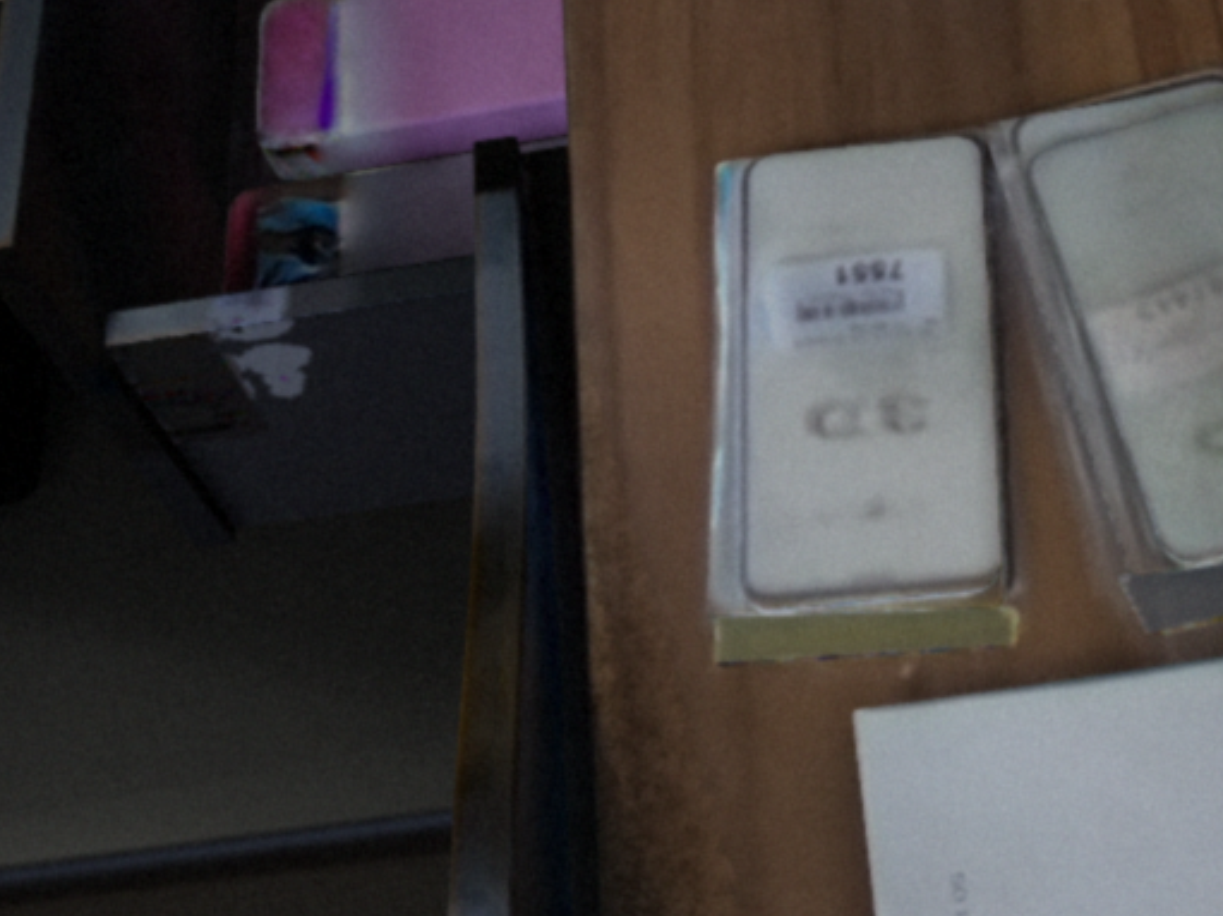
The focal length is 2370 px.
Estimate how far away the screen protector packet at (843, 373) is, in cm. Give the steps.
Actual size: about 6.8 cm
Opposite edges: (743, 378), (992, 367)
Size in the image = sqrt((992 - 743)^2 + (378 - 367)^2) = 249 px
Depth = focal length * actual size / size in the image = 2370 * 6.8 / 249 = 64.7 cm
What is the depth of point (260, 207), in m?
0.893
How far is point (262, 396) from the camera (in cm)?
80.4
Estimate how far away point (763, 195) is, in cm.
67.9
